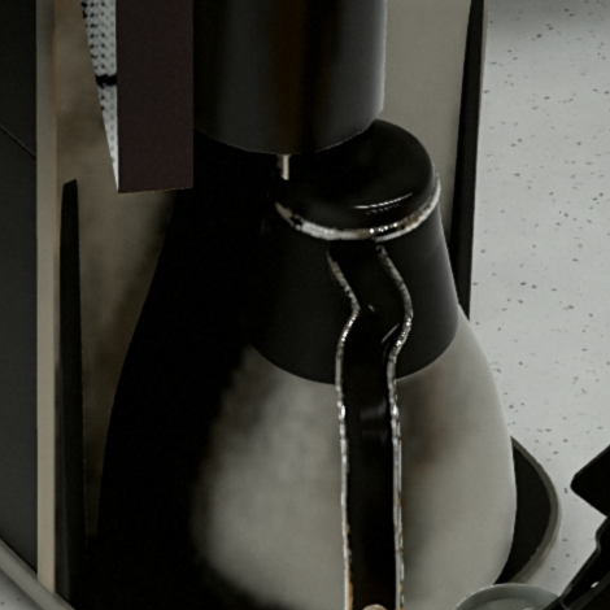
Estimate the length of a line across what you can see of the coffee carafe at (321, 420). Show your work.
Physical size ≈ 12.8 cm
Opposite edges: (186, 418), (507, 425)
Apparent size = sqrt((507 - 186)^2 + (425 - 418)^2) = 321 px
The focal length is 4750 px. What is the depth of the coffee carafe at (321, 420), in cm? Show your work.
Depth = focal length * physical size / apparent size = 4750 * 12.8 / 321 = 189.4 cm
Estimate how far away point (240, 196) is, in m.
1.985
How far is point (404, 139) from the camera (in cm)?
183.3
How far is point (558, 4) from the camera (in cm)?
226.6
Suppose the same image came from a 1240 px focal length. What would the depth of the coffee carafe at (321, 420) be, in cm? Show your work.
Depth = focal length * physical size / apparent size = 1240 * 12.8 / 321 = 49.4 cm
